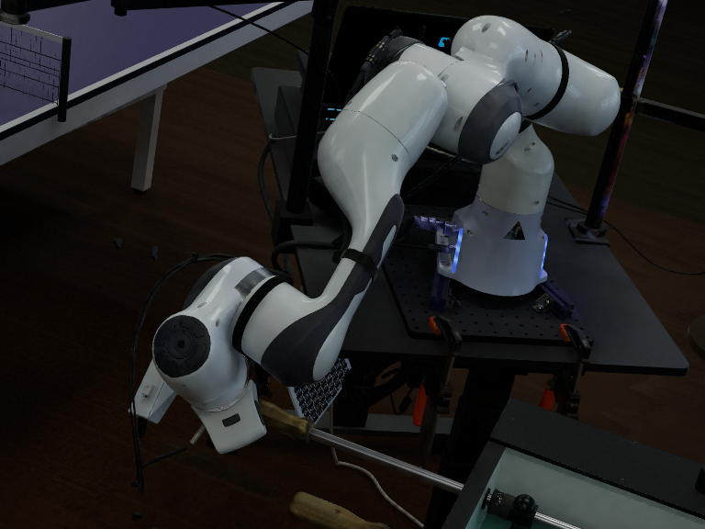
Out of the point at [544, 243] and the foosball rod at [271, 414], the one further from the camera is the point at [544, 243].
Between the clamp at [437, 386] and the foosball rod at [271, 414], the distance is 32 centimeters.
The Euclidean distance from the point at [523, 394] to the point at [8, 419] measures 134 centimeters.
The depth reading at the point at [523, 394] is 341 centimeters.
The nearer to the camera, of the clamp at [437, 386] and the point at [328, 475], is the clamp at [437, 386].
